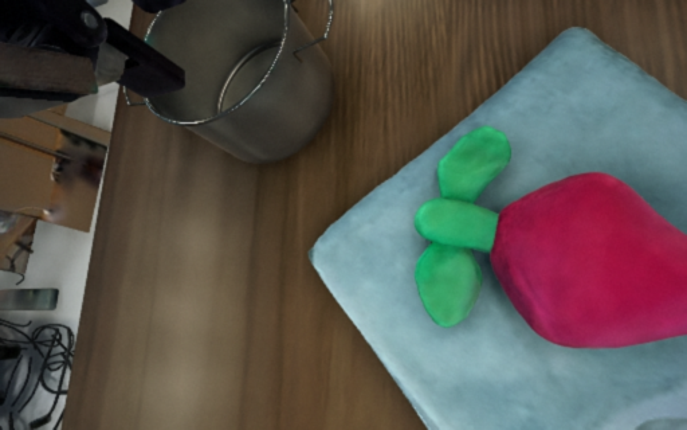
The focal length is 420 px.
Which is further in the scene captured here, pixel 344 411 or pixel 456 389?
pixel 344 411

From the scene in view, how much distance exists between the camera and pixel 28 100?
0.10 meters

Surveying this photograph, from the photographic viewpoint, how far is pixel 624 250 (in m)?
0.13

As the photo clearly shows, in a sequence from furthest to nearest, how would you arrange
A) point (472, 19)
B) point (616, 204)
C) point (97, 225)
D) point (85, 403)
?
point (97, 225) > point (85, 403) > point (472, 19) > point (616, 204)

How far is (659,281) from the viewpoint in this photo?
130 millimetres

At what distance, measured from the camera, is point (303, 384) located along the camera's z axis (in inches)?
9.09

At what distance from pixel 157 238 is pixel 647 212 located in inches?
10.87

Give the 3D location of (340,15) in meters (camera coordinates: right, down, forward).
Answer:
(-0.002, -0.131, 0.278)

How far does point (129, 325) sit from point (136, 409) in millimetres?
53

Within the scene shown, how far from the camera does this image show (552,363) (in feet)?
0.57

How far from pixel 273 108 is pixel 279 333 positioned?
0.13 m

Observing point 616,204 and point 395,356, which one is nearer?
point 616,204

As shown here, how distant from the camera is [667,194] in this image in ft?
0.54

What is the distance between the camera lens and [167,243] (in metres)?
0.29

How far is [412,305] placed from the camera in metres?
0.19

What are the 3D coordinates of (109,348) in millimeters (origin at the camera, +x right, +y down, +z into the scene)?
(-159, 90, 286)

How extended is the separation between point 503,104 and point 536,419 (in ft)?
0.45
